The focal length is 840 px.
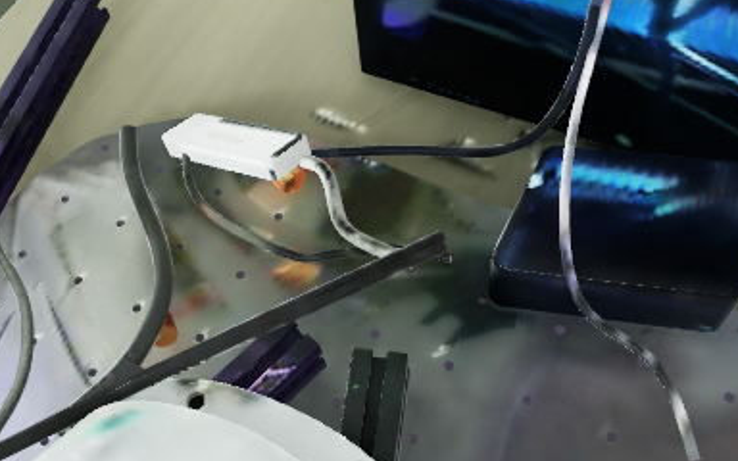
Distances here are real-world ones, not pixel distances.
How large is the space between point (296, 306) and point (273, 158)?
11.0 cm

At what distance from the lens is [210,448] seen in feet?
0.91

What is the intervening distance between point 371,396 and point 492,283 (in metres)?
0.08

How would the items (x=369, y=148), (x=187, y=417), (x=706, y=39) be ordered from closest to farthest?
1. (x=187, y=417)
2. (x=706, y=39)
3. (x=369, y=148)

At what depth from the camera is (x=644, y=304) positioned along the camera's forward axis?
0.39 metres

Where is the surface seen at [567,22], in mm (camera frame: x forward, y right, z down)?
(419, 96, -100)

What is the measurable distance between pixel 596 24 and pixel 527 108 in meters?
0.10

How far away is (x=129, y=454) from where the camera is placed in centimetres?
26.7

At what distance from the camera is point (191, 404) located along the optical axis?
358mm

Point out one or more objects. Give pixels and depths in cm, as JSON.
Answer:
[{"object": "power adapter", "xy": [270, 143], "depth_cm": 44.4}]

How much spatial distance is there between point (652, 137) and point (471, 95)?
102 mm

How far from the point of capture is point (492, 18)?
438mm

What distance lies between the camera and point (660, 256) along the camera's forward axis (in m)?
0.38

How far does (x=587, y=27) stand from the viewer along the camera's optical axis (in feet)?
1.27

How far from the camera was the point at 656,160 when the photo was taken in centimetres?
41.0

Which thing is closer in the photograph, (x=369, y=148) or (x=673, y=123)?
(x=673, y=123)

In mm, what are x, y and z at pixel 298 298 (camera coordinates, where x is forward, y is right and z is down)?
(352, -30, 29)

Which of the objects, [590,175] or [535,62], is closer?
[590,175]
